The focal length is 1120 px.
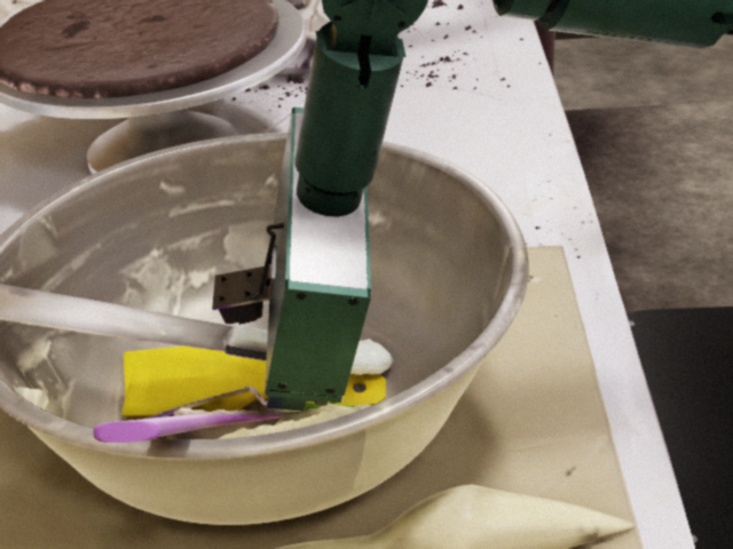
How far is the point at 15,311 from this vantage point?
68.2 centimetres

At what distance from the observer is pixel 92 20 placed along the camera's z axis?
1071 millimetres

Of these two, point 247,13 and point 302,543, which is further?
point 247,13

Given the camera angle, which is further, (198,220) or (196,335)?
(198,220)

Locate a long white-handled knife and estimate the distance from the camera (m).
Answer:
(156, 331), 0.720 m

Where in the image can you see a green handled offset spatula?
(214, 398)

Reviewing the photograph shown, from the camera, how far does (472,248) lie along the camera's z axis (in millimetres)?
759

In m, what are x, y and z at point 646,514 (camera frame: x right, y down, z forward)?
(0.168, 0.144, 0.674)

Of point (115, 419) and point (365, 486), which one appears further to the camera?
point (115, 419)

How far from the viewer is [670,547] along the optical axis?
0.651 metres

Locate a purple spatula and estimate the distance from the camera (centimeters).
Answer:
(181,423), 52.0 centimeters

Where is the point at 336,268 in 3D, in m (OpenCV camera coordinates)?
(-0.016, -0.003, 0.576)

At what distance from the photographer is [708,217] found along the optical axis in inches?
97.96

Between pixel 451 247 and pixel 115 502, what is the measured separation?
281 mm

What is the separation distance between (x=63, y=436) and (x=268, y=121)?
640 mm

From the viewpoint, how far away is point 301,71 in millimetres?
1239

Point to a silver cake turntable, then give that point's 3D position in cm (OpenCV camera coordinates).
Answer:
(147, 130), at (-21.0, -13.8, 107.5)

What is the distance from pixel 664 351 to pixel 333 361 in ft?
3.276

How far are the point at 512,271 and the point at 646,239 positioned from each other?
183.8cm

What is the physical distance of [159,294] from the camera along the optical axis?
2.746 feet

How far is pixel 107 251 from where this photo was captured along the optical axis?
81.3cm
